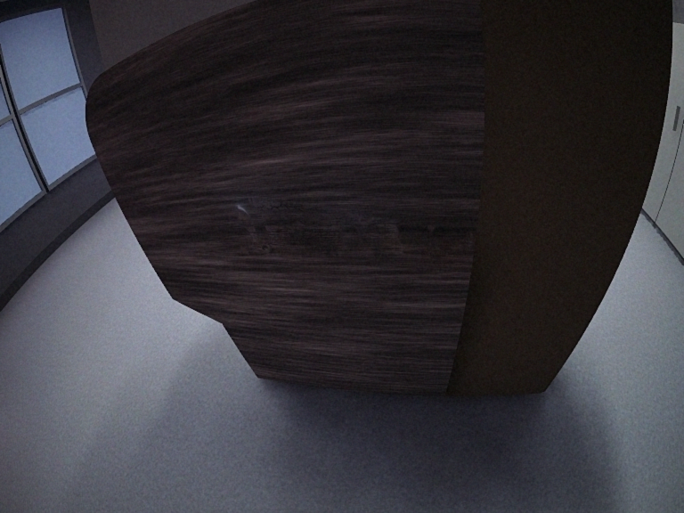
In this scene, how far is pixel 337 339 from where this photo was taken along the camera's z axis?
28.97 inches

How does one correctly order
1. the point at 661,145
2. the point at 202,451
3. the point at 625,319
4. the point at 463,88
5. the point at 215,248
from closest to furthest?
the point at 463,88
the point at 215,248
the point at 202,451
the point at 625,319
the point at 661,145

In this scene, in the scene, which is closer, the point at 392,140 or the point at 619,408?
the point at 392,140

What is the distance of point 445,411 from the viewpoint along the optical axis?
79.8cm

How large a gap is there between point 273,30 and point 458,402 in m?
0.973

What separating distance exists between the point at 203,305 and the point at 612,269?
0.957 metres

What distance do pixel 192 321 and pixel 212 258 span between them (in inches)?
29.61

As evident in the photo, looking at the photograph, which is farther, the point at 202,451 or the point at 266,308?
the point at 202,451

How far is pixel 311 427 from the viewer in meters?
0.825

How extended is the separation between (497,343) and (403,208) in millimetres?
414

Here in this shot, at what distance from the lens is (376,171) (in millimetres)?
448

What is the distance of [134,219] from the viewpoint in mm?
618

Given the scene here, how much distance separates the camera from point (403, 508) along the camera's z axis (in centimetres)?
60.0

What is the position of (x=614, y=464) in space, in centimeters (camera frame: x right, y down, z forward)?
(77.1, 58.9, 50.3)

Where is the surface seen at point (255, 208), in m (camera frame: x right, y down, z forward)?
(-0.153, -0.084, 0.535)

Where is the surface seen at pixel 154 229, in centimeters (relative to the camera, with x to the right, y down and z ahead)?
(-42.6, -6.2, 62.4)

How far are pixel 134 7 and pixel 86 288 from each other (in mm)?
1953

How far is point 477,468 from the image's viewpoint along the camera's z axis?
64.1 centimetres

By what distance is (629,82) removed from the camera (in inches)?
10.17

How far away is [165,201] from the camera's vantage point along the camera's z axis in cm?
56.5

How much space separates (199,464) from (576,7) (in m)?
1.307

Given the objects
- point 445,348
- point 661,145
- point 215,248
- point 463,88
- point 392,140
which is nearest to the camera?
point 463,88

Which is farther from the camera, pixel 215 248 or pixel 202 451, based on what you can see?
pixel 202 451
